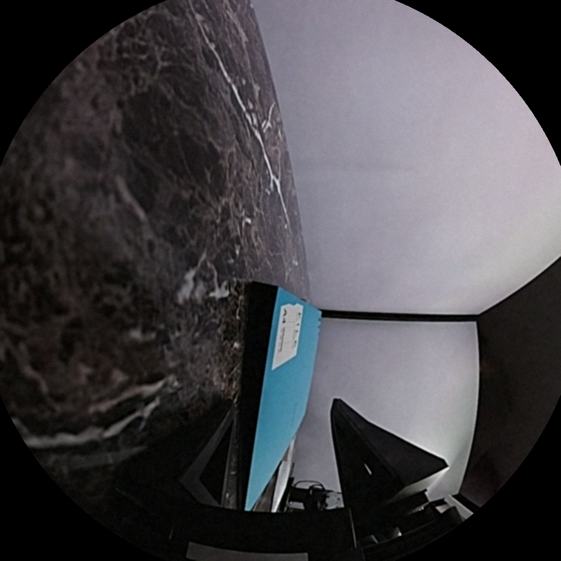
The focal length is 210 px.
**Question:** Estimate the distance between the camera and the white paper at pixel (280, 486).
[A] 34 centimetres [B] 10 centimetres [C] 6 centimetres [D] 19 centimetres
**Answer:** A

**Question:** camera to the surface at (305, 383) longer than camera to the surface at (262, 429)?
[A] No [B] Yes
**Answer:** B

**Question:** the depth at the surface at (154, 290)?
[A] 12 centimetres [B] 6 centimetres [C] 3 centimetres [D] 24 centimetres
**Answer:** B

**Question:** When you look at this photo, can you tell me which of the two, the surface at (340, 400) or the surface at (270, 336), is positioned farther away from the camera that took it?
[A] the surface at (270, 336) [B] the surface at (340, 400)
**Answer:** A

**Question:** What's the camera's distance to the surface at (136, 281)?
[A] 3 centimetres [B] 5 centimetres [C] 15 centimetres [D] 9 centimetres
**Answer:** B

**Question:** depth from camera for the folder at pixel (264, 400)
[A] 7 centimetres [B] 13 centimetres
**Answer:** B

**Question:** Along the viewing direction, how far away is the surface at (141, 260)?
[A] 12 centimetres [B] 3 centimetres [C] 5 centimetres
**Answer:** C

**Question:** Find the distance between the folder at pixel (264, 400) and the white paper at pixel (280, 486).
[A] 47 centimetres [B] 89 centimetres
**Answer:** A

